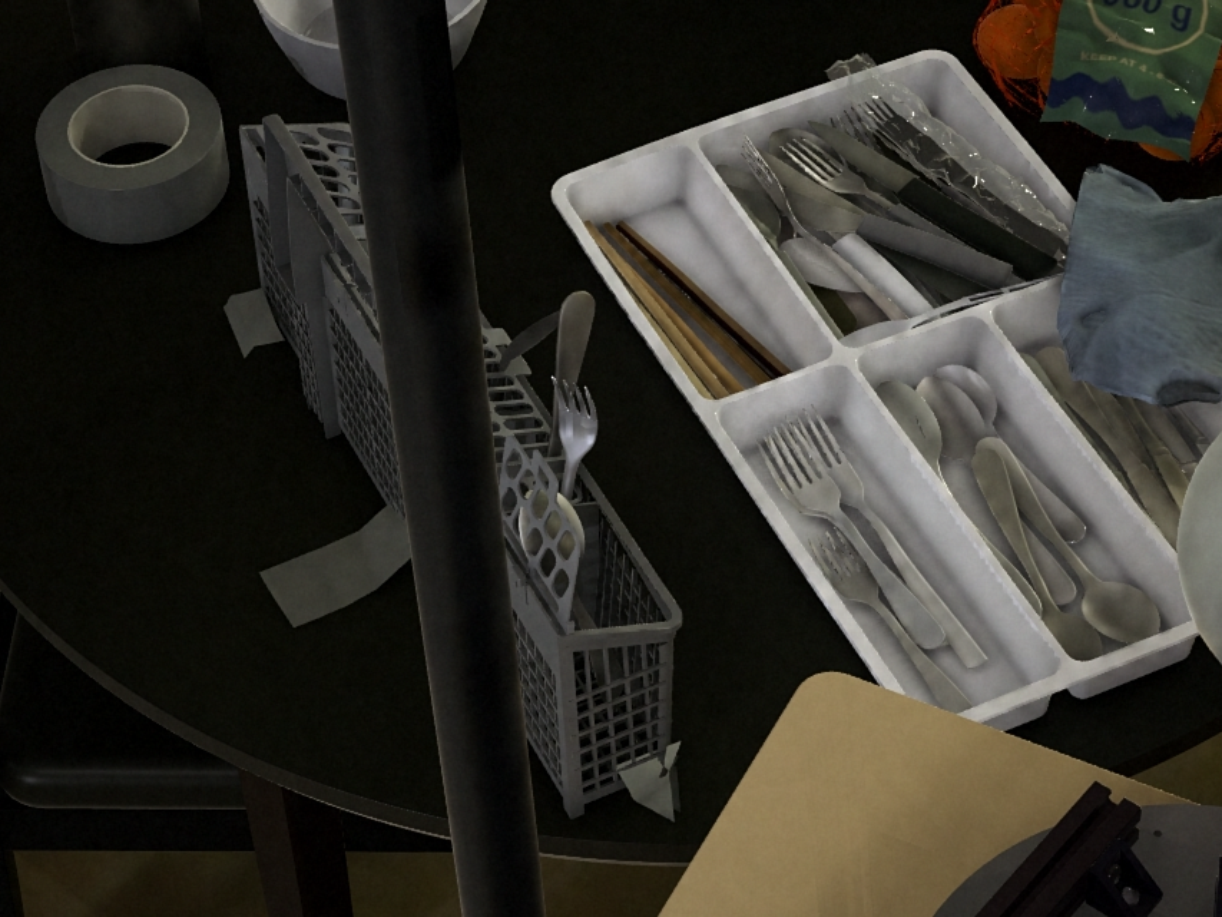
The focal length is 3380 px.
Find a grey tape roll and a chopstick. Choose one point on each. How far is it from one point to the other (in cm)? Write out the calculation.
Grey tape roll: pixel (192, 131), depth ≈ 218.8 cm
Chopstick: pixel (631, 239), depth ≈ 216.2 cm
Gap in the image plane ≈ 29.2 cm
Depth gap = 218.8 - 216.2 = 2.6 cm
Total distance = √(gap in the image plane² + depth gap²) = √(29.2² + 2.6²) = 29.3 cm
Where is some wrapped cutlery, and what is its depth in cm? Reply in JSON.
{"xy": [973, 181], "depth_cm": 213.5}
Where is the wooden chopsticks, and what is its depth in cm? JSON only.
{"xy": [656, 252], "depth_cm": 214.9}
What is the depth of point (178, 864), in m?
2.76
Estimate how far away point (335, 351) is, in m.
2.00
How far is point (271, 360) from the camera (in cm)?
211.4
